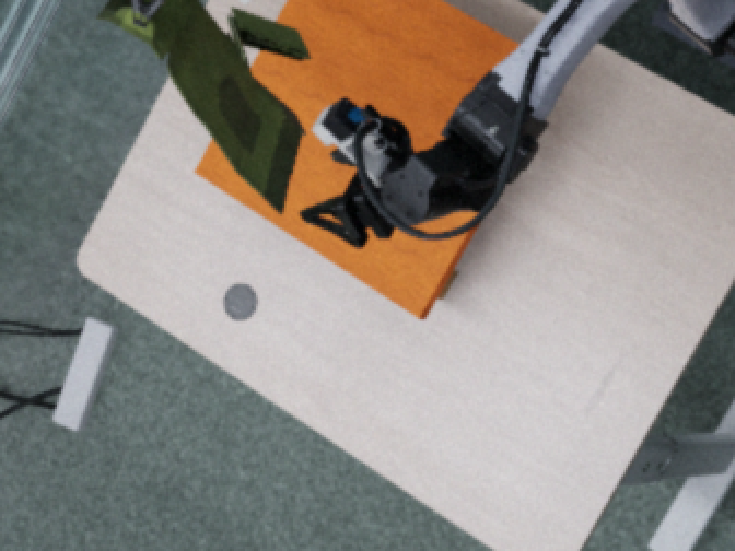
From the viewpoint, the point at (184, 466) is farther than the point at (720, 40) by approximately 1.14 m.
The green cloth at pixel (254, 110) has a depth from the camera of 2.31 m.
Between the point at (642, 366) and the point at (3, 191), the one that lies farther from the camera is the point at (3, 191).
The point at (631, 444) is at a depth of 2.46 m.
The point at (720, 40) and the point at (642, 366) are 0.41 m apart.
